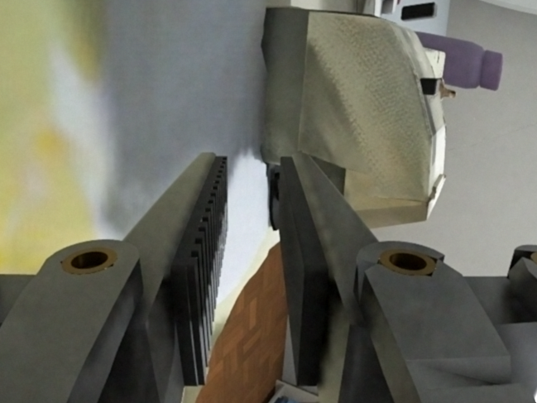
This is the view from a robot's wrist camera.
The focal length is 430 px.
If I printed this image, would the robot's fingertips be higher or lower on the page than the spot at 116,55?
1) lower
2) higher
1)
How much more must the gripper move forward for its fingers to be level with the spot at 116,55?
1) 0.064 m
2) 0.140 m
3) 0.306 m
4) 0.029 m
1)
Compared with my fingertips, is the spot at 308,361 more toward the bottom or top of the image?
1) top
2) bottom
2)
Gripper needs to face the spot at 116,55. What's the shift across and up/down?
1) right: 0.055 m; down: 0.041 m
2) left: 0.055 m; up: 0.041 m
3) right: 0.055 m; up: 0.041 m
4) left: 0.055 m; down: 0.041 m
2)
